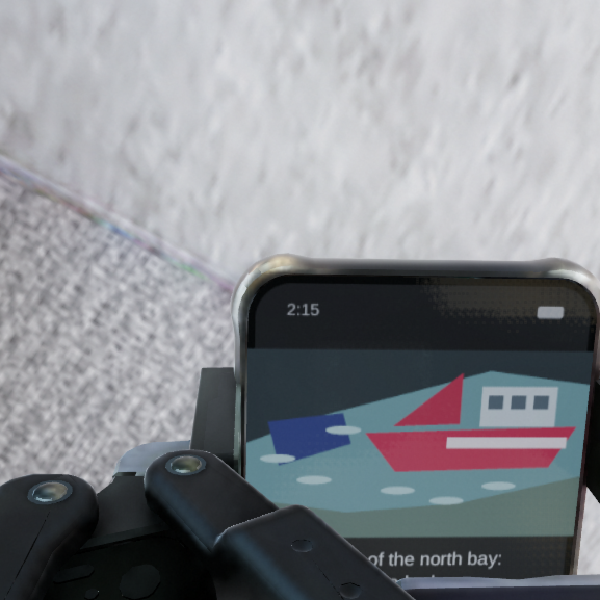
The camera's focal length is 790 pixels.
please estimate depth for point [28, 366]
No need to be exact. 0.20 m.
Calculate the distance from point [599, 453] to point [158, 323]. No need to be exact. 0.11 m.
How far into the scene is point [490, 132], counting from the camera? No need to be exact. 0.20 m.
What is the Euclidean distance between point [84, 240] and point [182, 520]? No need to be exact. 0.11 m.
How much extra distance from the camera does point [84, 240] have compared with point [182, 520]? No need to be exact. 0.10 m.
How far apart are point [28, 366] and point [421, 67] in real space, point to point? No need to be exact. 0.13 m.
